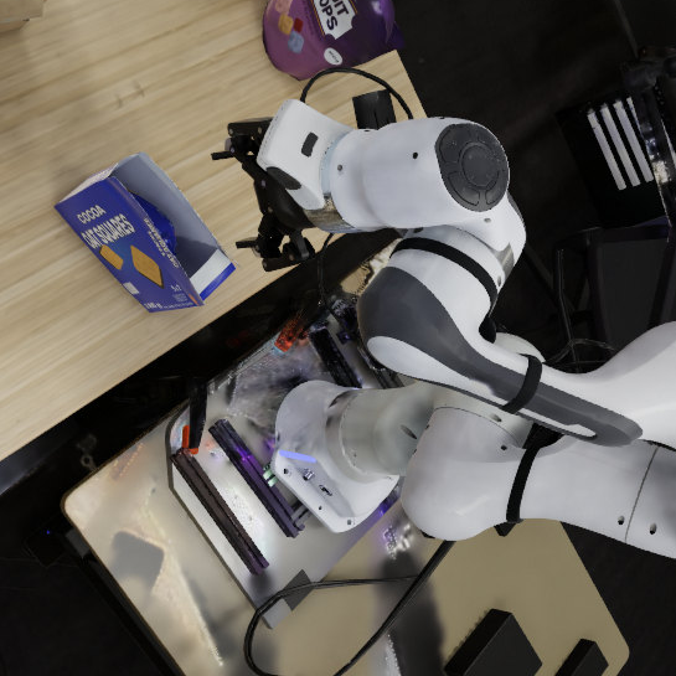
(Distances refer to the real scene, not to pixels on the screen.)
Q: What distance is there between the spot at pixel (x=450, y=292) and the spot at pixel (x=35, y=387)?
A: 57 cm.
Q: What's the distance to the blue box seen at (x=197, y=277) from the camera position?
A: 108 cm.
Q: Looking at this photo, what's the depth of the spot at pixel (x=450, y=292)?
A: 75 cm.
Q: The spot at pixel (x=35, y=387) or the spot at pixel (x=81, y=440), farther from camera?
A: The spot at pixel (x=81, y=440).
Q: Let me know the depth of the spot at pixel (x=602, y=293).
A: 227 cm.
